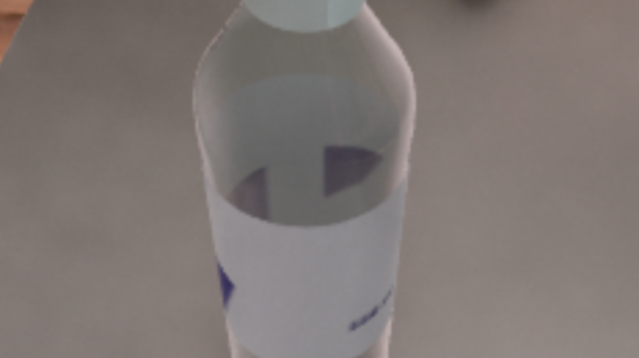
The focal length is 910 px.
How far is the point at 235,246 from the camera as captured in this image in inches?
10.68

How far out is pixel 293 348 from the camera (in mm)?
302

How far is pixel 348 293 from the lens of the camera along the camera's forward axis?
281mm

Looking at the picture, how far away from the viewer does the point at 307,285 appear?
272 mm

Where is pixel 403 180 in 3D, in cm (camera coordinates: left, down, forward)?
(-2.5, 0.0, 26.3)

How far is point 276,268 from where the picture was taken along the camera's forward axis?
268 millimetres

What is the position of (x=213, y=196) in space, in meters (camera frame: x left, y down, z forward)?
(0.029, 0.005, 0.264)

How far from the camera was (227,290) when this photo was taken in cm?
30.1

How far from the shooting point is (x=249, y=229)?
0.850 ft

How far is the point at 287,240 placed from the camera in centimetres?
25.6

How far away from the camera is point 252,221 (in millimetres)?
255

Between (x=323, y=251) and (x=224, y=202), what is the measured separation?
0.101ft

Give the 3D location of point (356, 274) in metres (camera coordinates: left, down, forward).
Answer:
(-0.011, 0.029, 0.275)
